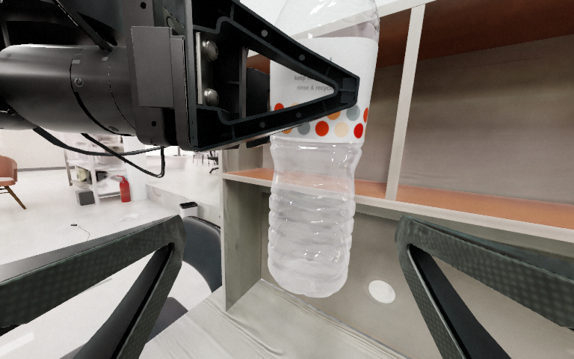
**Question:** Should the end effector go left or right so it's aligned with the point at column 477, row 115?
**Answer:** right

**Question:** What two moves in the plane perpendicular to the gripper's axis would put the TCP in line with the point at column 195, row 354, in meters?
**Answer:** 0.176 to the left, then 0.393 down

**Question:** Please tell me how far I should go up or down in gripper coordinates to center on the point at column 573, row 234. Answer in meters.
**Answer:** 0.049 down

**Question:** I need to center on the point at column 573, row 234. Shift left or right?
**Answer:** right

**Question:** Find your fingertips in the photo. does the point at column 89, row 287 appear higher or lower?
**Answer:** lower

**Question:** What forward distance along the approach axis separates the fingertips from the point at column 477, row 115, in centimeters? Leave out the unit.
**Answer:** 21.1

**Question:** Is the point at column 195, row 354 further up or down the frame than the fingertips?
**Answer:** down

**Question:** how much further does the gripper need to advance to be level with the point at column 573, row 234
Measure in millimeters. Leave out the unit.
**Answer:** 53

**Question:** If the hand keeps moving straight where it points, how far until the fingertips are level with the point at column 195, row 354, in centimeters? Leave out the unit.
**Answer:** 11.4

